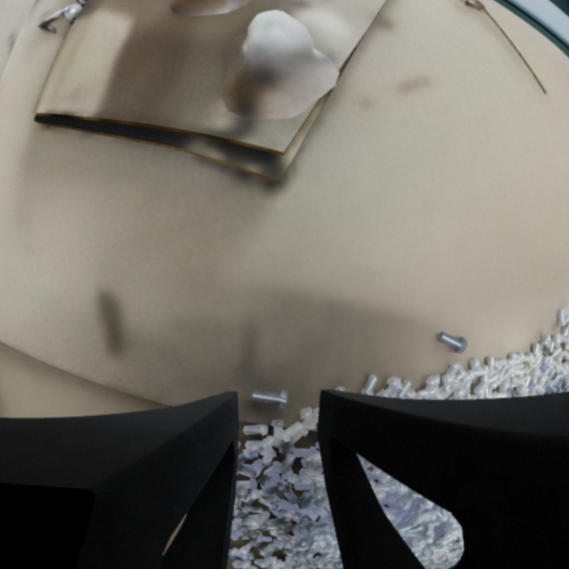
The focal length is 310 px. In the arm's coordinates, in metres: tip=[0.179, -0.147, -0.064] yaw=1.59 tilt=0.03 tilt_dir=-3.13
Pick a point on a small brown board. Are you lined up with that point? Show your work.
Small brown board: at (226, 72)
Where the gripper would land: (277, 400)
Offset right in the image ≈ -0.015 m
Offset up in the image ≈ 0.095 m
Image right, in the arm's axes = (cos(yaw), sin(yaw)) = (cos(1.59), sin(1.59)) = (-0.019, 1.000)
Image up, in the arm's axes = (-sin(yaw), cos(yaw)) = (-1.000, -0.019)
Move = offset right × image right + offset up × image up = -0.015 × (-0.019, 1.000) + 0.095 × (-1.000, -0.019) = (-0.095, -0.017) m
New position = tip + move = (0.179, -0.147) + (-0.095, -0.017) = (0.084, -0.164) m
Distance to move = √((-0.095)² + (-0.017)²) = 0.097 m
Lined up (within 0.02 m)? 0.097 ≥ 0.02, so no
